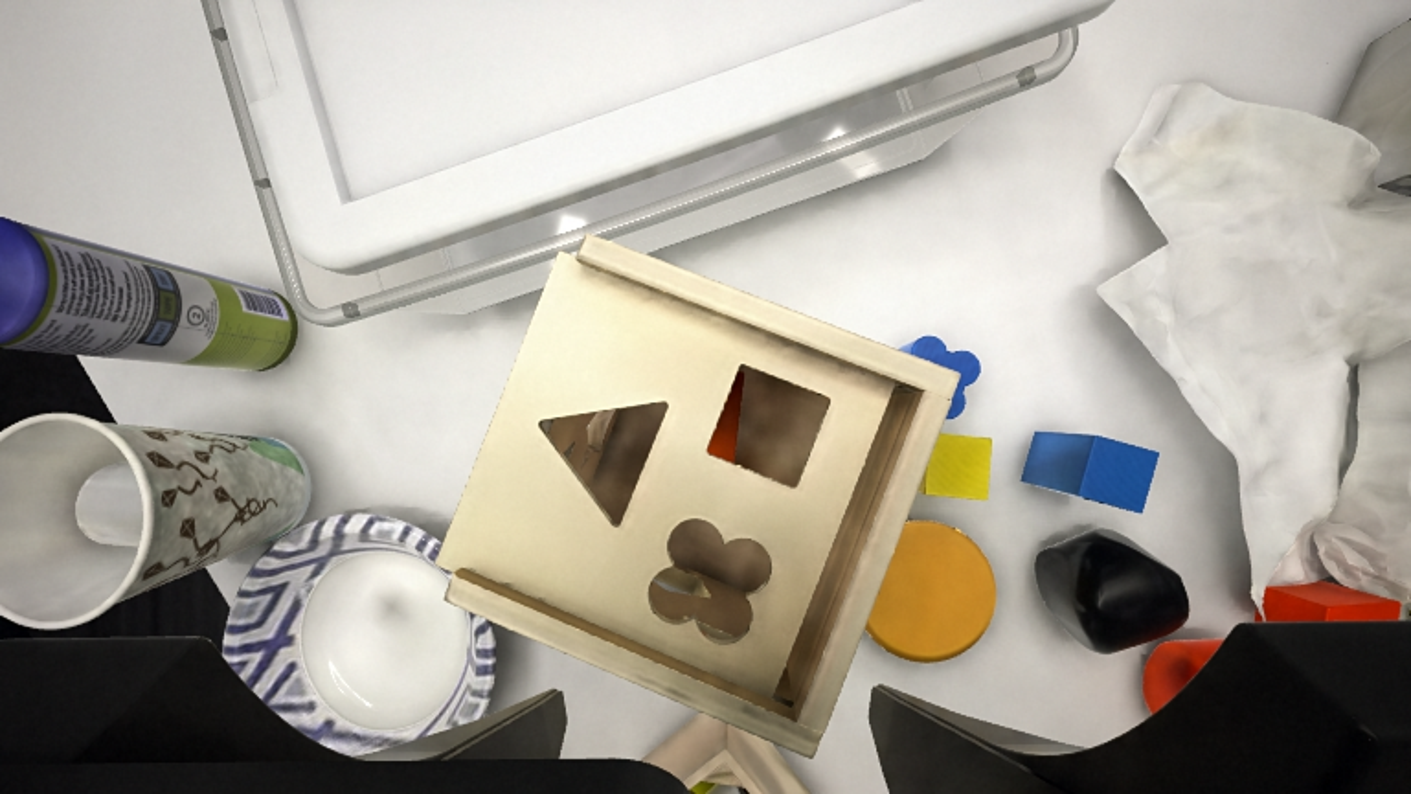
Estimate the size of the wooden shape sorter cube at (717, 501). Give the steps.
Physical span ≈ 15.0 cm
Edge pixels: (494, 415), (888, 567)
Span in the image = sqrt((888 - 494)^2 + (567 - 415)^2) = 422 px
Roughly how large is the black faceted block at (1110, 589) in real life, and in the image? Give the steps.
Physical span ≈ 6.1 cm
Edge pixels: (1051, 613), (1170, 566)
Span in the image = sqrt((1170 - 1051)^2 + (613 - 566)^2) = 128 px
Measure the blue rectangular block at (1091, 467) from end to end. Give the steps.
Physical span ≈ 6.2 cm
Edge pixels: (1029, 451), (1151, 483)
Span in the image = sqrt((1151 - 1029)^2 + (483 - 451)^2) = 126 px
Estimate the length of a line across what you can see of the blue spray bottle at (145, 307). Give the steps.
Physical span ≈ 5.0 cm
Edge pixels: (140, 361), (150, 257)
Span in the image = sqrt((150 - 140)^2 + (361 - 257)^2) = 104 px
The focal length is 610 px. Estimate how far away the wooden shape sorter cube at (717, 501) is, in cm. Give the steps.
Distance from the camera = focal length * physical span / span in the image = 610 * 15.0 / 422 = 21.7 cm
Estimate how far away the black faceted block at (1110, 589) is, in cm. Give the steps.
Distance from the camera = focal length * physical span / span in the image = 610 * 6.1 / 128 = 29.1 cm
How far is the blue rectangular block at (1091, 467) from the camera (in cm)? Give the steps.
Distance from the camera = focal length * physical span / span in the image = 610 * 6.2 / 126 = 30.0 cm
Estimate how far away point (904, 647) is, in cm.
32.5
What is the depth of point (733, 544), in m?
0.336
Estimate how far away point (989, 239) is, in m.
0.345
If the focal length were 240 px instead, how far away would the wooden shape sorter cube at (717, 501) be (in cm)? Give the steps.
Distance from the camera = focal length * physical span / span in the image = 240 * 15.0 / 422 = 8.5 cm
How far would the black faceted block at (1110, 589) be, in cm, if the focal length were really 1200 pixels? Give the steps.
Distance from the camera = focal length * physical span / span in the image = 1200 * 6.1 / 128 = 57.2 cm
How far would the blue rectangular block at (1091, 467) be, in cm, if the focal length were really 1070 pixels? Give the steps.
Distance from the camera = focal length * physical span / span in the image = 1070 * 6.2 / 126 = 52.7 cm
